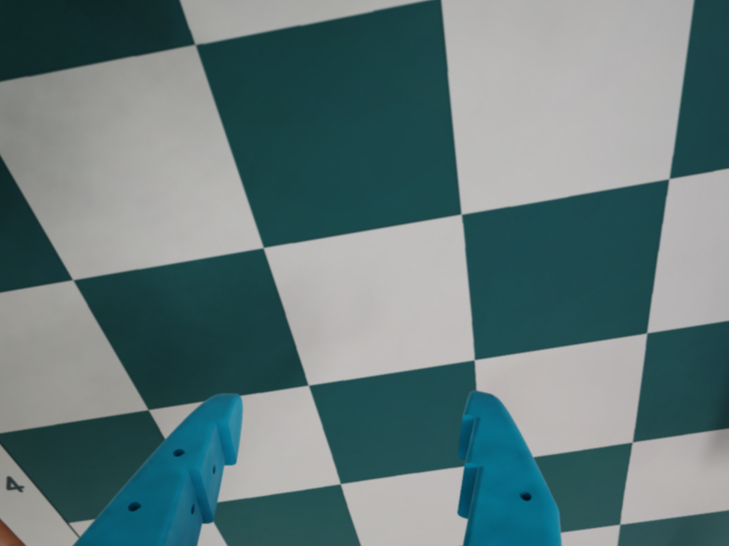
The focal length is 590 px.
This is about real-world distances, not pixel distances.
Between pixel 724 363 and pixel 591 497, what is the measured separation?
82 mm

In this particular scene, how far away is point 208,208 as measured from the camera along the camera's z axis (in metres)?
0.161

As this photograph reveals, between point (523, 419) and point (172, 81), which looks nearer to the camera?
point (172, 81)

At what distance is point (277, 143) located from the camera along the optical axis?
0.493 feet

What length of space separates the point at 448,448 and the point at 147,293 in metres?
0.124

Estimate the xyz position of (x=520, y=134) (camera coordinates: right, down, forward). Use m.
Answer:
(0.040, -0.036, 0.151)

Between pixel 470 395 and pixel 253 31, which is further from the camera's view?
pixel 253 31

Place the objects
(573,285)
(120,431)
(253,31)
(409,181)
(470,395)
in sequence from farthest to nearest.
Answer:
1. (120,431)
2. (573,285)
3. (409,181)
4. (253,31)
5. (470,395)

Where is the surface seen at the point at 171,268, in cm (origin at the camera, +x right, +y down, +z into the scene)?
(-5.6, -0.1, 17.2)

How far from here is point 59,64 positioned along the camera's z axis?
5.41 inches

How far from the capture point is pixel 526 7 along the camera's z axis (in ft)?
0.437

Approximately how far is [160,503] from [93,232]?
4.10 inches

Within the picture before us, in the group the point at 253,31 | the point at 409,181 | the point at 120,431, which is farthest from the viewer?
the point at 120,431

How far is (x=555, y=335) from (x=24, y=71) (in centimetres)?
16.7

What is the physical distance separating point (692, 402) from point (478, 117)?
0.141 metres

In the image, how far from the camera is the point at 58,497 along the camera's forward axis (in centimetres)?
23.3

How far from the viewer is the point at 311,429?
0.215 m

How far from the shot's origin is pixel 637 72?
143 millimetres

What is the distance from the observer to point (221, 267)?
17.2 centimetres

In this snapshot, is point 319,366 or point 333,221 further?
point 319,366

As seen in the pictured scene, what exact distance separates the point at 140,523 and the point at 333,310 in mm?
108

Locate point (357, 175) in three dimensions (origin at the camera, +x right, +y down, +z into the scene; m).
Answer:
(-0.002, -0.026, 0.156)

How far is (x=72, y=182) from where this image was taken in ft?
0.508
